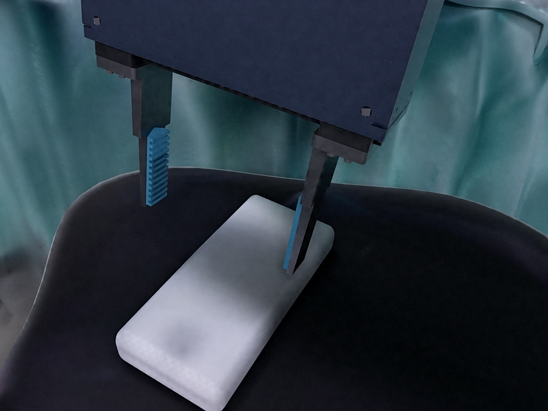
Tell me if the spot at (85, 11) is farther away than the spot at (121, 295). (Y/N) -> N
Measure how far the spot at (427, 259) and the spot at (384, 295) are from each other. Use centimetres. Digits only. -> 5
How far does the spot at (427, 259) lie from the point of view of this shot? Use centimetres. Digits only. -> 37
